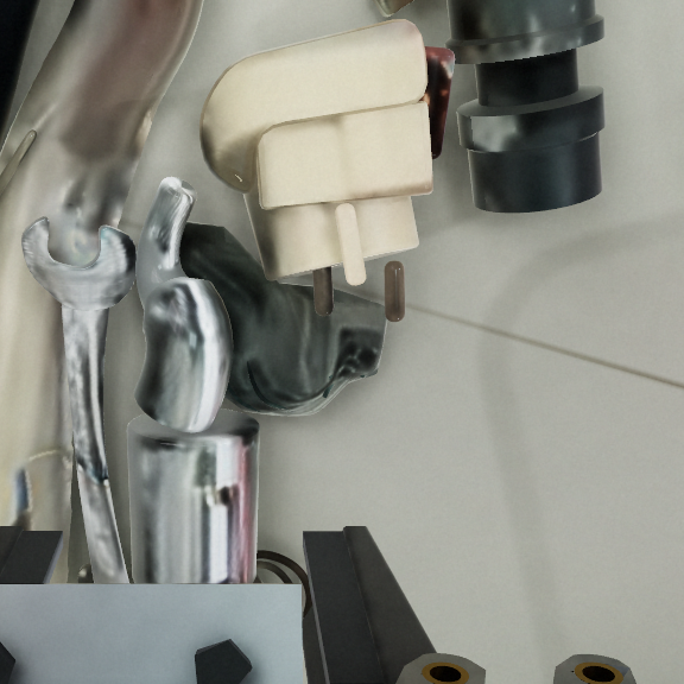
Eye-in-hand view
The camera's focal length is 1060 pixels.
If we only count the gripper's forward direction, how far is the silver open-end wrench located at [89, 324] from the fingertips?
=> about 64 mm
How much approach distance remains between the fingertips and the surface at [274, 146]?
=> about 37 mm
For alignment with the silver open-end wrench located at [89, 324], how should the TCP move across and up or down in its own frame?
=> left by 25 mm, then up by 37 mm
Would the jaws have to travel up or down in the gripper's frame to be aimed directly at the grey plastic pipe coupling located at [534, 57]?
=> up
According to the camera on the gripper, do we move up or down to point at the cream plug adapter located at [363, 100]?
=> up
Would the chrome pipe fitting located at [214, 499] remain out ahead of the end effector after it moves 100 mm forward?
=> no
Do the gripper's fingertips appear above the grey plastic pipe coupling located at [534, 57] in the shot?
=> no
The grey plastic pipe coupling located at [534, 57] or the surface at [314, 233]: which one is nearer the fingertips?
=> the surface at [314, 233]
